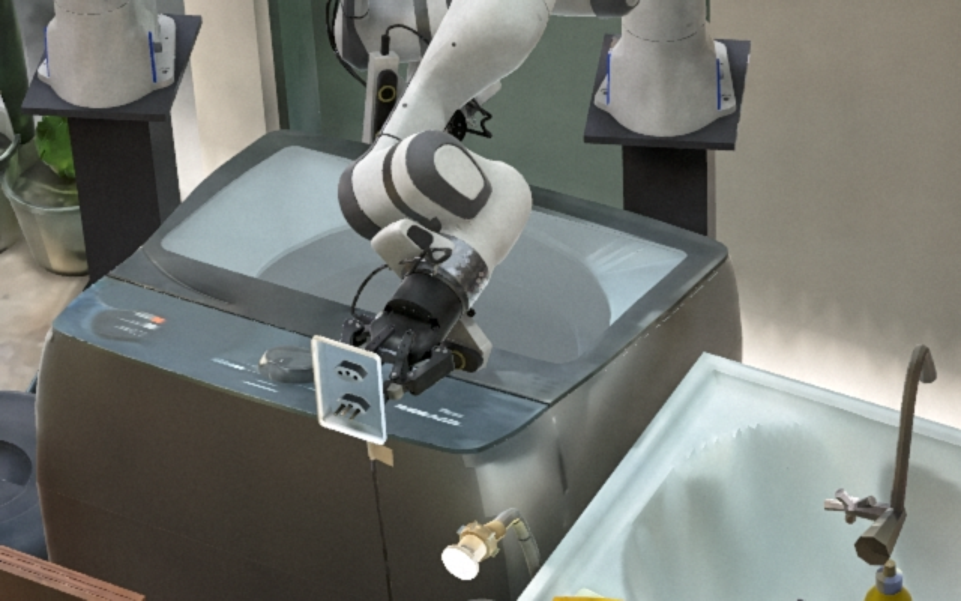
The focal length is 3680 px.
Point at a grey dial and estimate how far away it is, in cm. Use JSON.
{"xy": [284, 368], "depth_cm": 427.6}
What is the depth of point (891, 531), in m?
3.733
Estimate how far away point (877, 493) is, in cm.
437.5
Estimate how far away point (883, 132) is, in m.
5.467
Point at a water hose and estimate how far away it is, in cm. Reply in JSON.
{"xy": [517, 516], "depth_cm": 410.6}
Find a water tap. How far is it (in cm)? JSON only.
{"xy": [473, 546], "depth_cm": 404.6}
